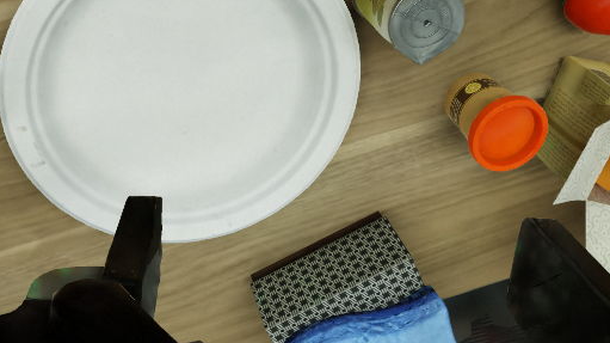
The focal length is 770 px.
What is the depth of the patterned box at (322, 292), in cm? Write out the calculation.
Actual size ~ 10.9 cm
Opposite edges: (262, 323), (408, 250)
Apparent size = sqrt((408 - 262)**2 + (323 - 250)**2) = 163 px
Distance = focal length * actual size / apparent size = 770 * 10.9 / 163 = 51.5 cm
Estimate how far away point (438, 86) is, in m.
0.517
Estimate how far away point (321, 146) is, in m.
0.497
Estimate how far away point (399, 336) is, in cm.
50.7
